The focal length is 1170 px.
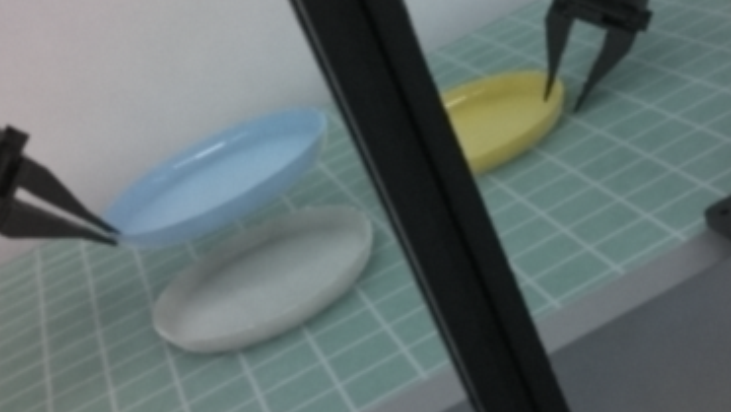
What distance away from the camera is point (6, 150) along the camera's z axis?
31.52 inches

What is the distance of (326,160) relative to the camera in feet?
3.676

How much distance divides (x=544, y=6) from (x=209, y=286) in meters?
0.541

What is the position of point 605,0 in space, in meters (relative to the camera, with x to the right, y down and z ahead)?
(0.194, -0.166, 0.935)

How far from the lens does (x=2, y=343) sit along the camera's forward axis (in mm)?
1031

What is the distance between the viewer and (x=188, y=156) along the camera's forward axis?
0.950 meters

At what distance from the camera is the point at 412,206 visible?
39.1cm

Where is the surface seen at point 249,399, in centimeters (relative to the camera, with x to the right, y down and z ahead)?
(-7.6, 12.7, 77.5)

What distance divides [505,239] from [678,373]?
0.782 meters

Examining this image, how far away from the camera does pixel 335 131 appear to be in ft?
3.890

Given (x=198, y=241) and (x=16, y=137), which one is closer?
(x=16, y=137)

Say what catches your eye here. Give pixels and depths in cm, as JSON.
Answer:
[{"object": "light blue plate", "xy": [203, 182], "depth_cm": 90.4}, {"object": "white plate", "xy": [282, 249], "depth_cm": 96.4}]

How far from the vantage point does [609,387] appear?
4.903 feet

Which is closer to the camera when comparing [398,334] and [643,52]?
[398,334]

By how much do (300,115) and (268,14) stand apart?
0.349 metres

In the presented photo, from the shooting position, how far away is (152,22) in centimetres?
120.3

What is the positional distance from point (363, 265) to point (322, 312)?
0.051m

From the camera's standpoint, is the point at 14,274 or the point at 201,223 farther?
the point at 14,274
